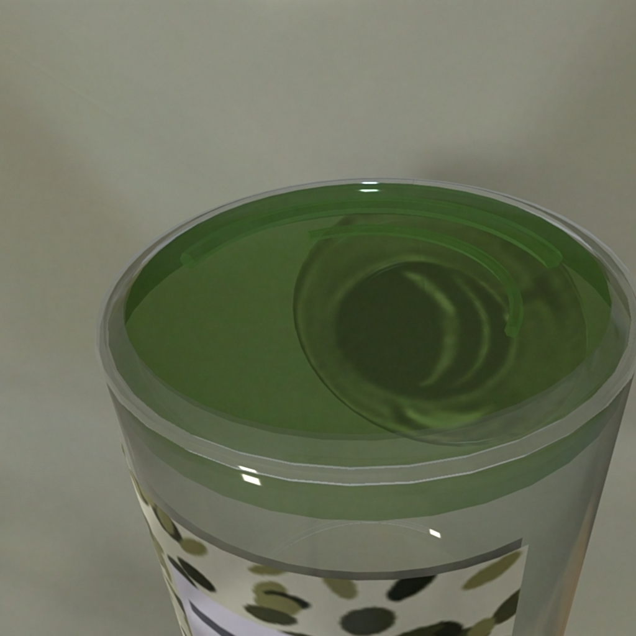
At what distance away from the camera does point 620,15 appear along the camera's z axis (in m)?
0.094

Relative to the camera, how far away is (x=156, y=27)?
12.1 cm

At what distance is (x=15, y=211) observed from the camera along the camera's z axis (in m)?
0.163

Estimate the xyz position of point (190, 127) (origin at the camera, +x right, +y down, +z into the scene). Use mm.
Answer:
(-26, -39, 133)

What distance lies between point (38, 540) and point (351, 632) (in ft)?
0.689

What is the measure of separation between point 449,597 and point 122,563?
0.191 meters

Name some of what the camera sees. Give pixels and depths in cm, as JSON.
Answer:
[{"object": "clear soap bottle", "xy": [377, 415], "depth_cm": 6.9}]

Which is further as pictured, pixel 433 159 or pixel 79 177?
pixel 79 177

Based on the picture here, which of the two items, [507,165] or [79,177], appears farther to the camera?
[79,177]

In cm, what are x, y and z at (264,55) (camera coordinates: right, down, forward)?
(-1.0, -4.7, 11.7)

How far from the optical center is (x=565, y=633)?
0.171m

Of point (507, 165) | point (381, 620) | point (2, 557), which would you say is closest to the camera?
point (381, 620)

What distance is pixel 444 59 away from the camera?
0.350 ft

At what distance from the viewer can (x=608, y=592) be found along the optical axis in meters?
0.160

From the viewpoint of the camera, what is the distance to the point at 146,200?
0.489 feet

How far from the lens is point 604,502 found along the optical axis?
0.149m

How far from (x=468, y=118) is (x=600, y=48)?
0.074 ft
